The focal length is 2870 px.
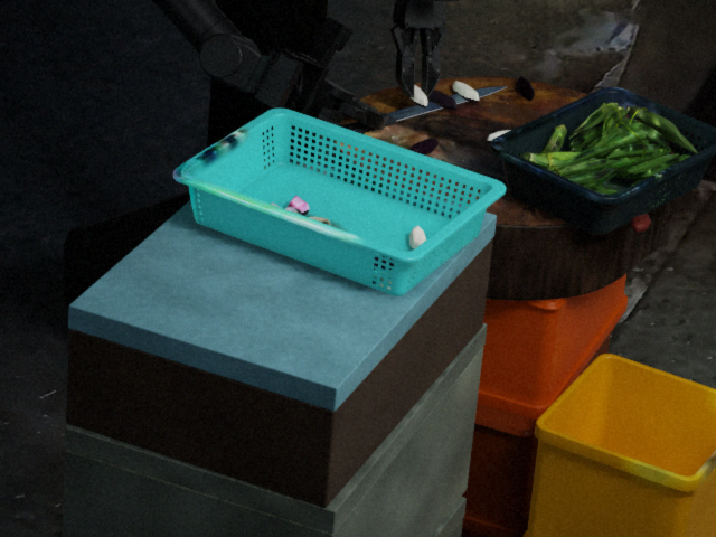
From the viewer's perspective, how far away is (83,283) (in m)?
5.550

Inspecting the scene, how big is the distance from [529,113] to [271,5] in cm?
56.4

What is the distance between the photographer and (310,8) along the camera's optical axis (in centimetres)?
528.7

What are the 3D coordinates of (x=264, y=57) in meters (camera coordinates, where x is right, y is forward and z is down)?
(-0.151, 4.634, -0.341)

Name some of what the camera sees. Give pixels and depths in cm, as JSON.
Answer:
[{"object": "rectangular block", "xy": [236, 391], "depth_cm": 408.5}, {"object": "teal plastic basket", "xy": [244, 197], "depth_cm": 428.8}]

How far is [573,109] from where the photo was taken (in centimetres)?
479.6

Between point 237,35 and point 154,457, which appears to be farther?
point 237,35

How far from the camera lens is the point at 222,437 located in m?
4.132

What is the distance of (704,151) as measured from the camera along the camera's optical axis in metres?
4.685

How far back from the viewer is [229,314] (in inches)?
163.70

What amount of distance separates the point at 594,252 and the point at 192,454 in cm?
85.7

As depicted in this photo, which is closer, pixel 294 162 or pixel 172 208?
pixel 294 162

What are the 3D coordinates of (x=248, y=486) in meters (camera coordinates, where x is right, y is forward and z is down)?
(-0.158, 4.149, 0.315)

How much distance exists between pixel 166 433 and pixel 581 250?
0.846m

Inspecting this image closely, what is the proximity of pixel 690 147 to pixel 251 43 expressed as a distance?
2.456ft

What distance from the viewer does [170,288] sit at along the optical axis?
4211 mm

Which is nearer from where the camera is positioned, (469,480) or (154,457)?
(154,457)

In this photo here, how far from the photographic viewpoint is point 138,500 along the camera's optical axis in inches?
167.17
